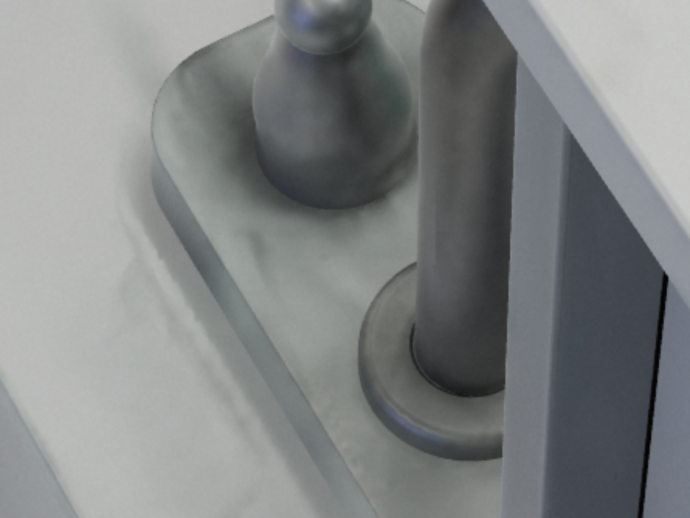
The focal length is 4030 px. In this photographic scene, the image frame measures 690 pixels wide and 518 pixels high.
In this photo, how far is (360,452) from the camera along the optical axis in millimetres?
682

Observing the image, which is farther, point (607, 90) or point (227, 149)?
point (227, 149)

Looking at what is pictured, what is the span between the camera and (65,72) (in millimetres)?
738

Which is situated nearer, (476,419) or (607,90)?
(607,90)

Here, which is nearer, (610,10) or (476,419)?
(610,10)

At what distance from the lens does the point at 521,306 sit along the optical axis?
1.233 ft

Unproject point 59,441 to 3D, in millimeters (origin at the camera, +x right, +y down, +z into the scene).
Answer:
(-50, 32, 701)

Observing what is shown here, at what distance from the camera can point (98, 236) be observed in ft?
2.365

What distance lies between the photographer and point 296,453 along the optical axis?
2.294 feet

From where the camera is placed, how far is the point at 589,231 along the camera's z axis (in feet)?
1.170

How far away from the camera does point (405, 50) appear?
721 millimetres

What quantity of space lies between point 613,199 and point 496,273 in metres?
0.291

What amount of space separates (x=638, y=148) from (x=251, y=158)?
0.425 meters

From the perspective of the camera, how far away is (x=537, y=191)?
355mm

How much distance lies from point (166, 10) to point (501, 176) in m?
0.143

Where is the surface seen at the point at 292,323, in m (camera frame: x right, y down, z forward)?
(-0.009, 0.011, 0.694)

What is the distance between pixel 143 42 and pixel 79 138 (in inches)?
0.92
